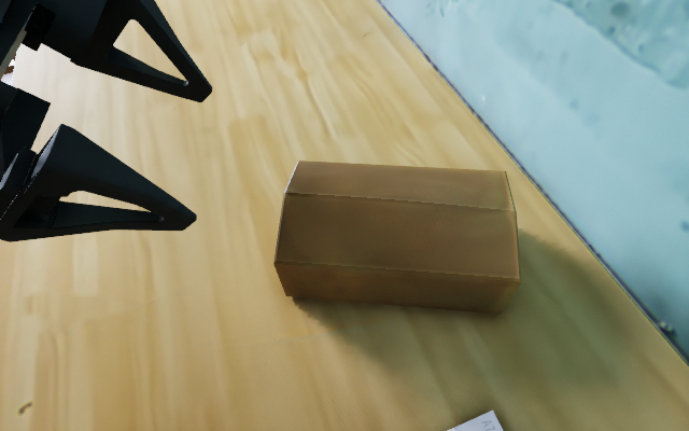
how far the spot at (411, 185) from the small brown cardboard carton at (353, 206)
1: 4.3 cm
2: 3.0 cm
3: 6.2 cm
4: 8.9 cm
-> 1
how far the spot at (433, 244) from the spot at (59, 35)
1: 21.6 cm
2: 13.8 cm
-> 1
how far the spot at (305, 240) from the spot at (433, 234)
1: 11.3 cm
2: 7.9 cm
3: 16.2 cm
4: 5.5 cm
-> 2
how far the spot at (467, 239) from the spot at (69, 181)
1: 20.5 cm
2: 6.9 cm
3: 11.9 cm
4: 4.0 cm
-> 1
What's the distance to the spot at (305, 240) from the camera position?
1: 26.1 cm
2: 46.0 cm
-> 1
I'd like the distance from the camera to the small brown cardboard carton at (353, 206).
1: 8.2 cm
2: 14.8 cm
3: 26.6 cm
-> 3
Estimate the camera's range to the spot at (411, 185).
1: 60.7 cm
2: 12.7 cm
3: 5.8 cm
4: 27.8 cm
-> 4
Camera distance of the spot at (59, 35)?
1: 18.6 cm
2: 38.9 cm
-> 1
